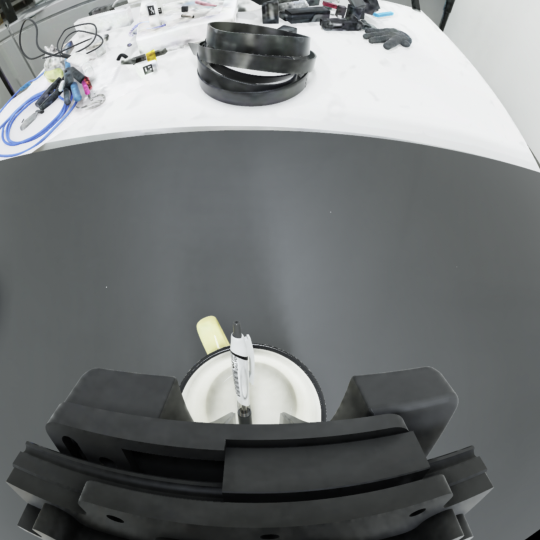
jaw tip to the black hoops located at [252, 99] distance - 420 millimeters
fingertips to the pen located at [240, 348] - 42 millimeters
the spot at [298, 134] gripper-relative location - right 57 millimeters, up 167 millimeters and forward 293 millimeters
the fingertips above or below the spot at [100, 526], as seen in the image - above
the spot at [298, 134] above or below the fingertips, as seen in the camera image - above
